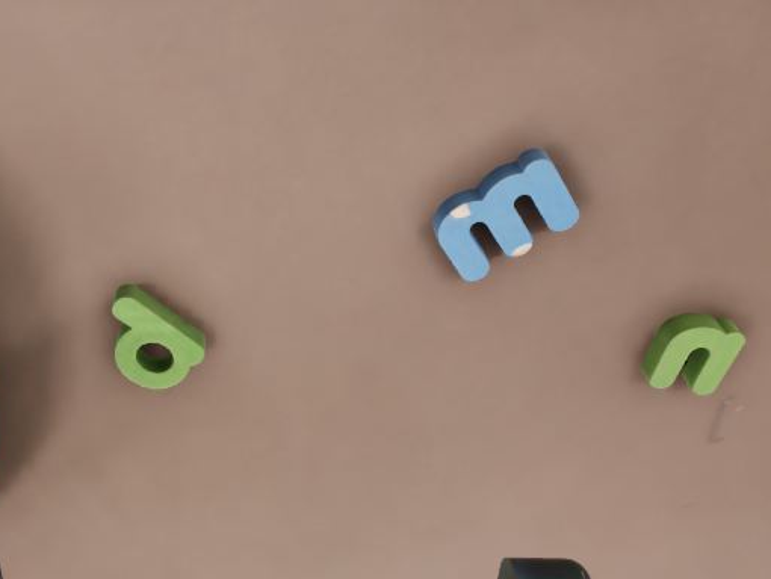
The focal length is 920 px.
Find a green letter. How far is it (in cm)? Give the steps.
Position in the image: (139, 313)
Endpoints: (124, 374), (170, 310)
Apparent size = sqrt((170 - 124)^2 + (374 - 310)^2) = 79 px
Actual size: about 2.5 cm
Distance = focal length * actual size / apparent size = 920 * 2.5 / 79 = 29.1 cm
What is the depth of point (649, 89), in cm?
24.2
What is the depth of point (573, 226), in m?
0.265
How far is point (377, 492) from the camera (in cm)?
32.4
